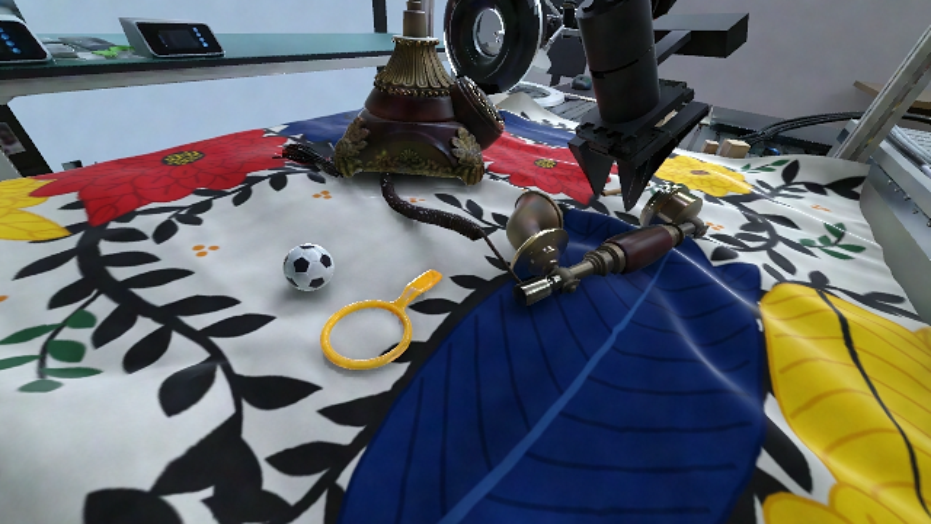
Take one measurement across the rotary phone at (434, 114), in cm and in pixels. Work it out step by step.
Actual span ≈ 16.3 cm
Edges: (373, 84), (492, 143)
Span in the image = √((492 - 373)² + (143 - 84)²) = 133 px
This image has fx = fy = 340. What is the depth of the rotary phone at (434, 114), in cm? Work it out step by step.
Depth = focal length · actual span / span in the image = 340 · 16.3 / 133 = 41.7 cm
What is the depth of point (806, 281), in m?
0.330
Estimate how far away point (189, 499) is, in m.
0.143
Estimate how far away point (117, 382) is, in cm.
18.2
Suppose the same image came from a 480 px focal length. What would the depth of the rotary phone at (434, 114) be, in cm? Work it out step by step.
Depth = focal length · actual span / span in the image = 480 · 16.3 / 133 = 58.8 cm
